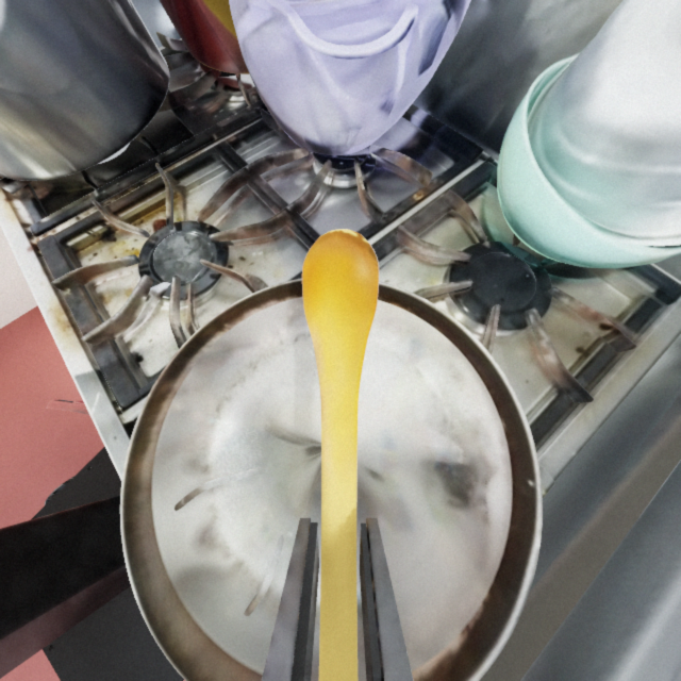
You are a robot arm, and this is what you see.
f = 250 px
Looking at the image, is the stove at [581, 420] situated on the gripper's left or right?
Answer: Right
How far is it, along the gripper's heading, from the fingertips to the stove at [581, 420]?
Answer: Around 11.9 centimetres
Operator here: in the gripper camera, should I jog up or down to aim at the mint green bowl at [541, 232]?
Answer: Up
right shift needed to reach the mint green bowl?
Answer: Yes
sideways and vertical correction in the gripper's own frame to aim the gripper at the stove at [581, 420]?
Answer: 21.1 centimetres right, then 1.9 centimetres down
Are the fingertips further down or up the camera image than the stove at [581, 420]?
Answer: Down
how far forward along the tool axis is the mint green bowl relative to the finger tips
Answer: Around 14.3 centimetres
